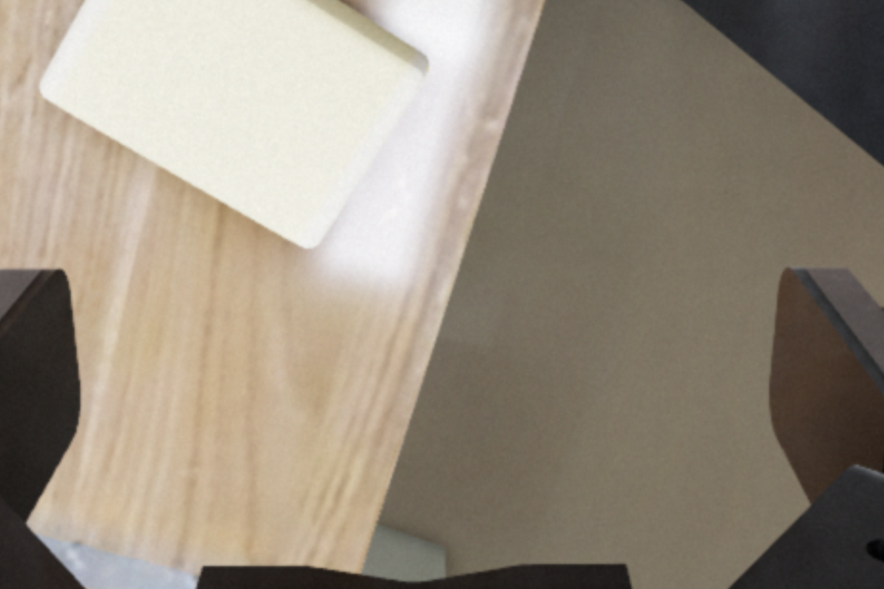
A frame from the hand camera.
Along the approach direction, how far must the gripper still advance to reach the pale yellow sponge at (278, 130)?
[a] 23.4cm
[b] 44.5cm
[a] 23.4cm
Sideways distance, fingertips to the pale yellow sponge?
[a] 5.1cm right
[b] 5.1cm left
[b] 5.1cm left
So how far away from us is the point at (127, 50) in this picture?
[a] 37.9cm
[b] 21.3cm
[a] 37.9cm
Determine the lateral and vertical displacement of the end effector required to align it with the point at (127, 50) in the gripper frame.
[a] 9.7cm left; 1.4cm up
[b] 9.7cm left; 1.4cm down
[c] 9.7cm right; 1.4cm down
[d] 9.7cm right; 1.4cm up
[b] 9.7cm left; 1.4cm down
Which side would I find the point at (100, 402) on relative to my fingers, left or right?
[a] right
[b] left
[b] left
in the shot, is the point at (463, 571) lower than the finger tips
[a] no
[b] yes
[b] yes
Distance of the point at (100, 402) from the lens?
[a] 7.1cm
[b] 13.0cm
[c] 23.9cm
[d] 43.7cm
[d] 43.7cm
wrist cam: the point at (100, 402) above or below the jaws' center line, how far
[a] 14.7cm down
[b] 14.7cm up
[a] 14.7cm down
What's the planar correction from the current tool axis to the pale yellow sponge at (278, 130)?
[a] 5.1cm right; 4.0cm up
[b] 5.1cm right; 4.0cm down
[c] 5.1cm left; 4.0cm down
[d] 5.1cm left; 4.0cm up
[c] 5.1cm left; 4.0cm down
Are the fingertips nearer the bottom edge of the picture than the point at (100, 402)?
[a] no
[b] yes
[a] no
